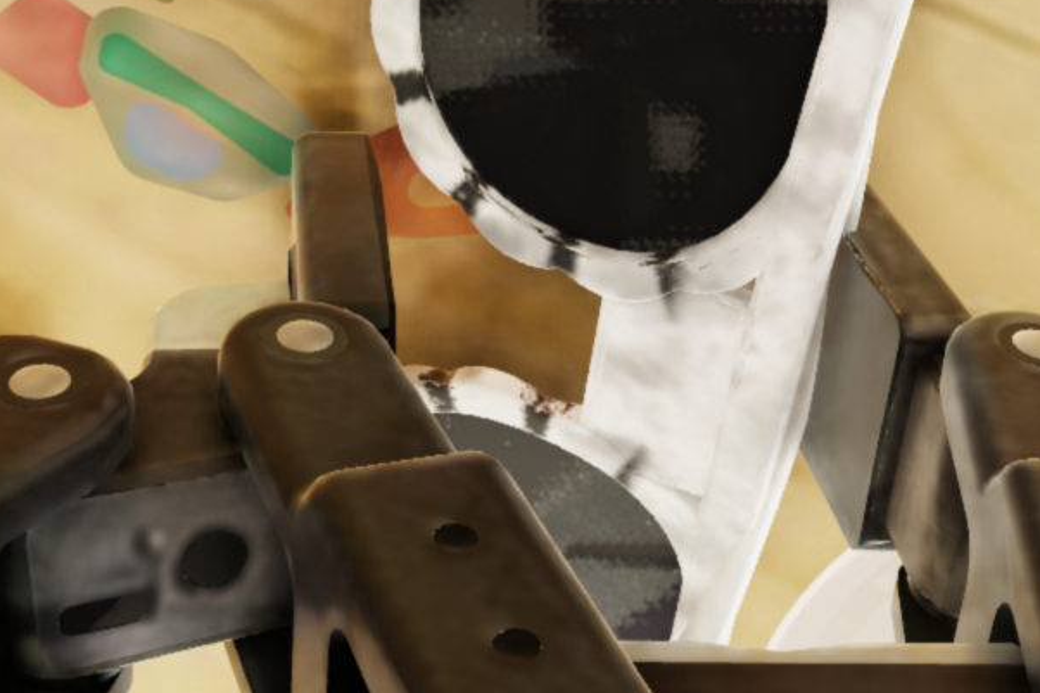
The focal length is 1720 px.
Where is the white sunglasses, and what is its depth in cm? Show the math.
Position in the image: (646, 47)
Opposite edges: (375, 46), (865, 181)
Size in pixels = √((865 - 375)² + (181 - 46)²) = 508 px
True size ≈ 4.4 cm
Distance from the camera = focal length × true size / size in pixels = 1720 × 4.4 / 508 = 14.9 cm
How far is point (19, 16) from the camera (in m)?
0.159
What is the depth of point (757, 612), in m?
0.208
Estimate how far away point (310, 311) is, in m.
0.124
